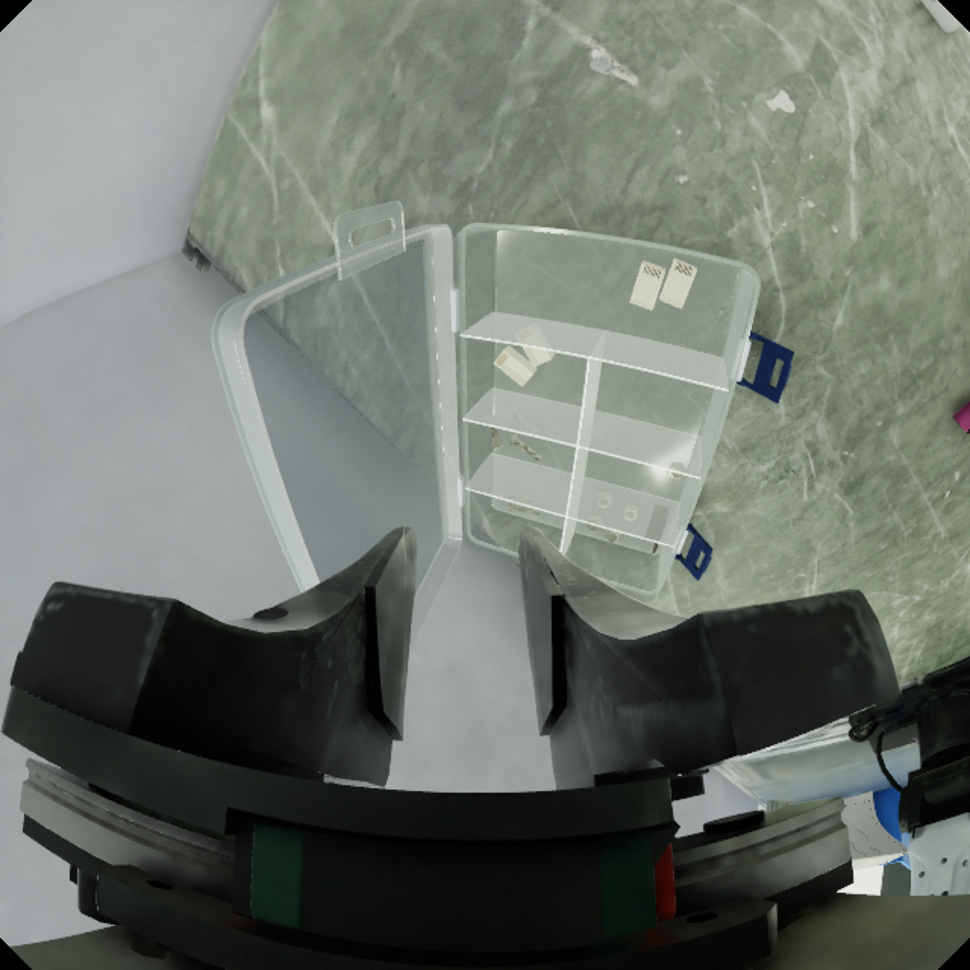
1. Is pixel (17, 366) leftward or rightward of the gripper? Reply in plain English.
Left, as far as I can tell.
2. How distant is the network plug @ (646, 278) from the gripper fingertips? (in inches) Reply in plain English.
5.6 inches, roughly.
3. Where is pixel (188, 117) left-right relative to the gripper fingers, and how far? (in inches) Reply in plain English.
From here, 7.8 inches left.
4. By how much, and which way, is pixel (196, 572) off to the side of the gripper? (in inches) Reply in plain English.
Best guess: 6.7 inches left.
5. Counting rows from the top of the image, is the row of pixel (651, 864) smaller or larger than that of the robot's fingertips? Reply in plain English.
The row number is larger for pixel (651, 864).
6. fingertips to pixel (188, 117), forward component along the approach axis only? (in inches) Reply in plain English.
Close to 9.8 inches.
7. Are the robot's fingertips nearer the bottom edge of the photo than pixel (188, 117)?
Yes.
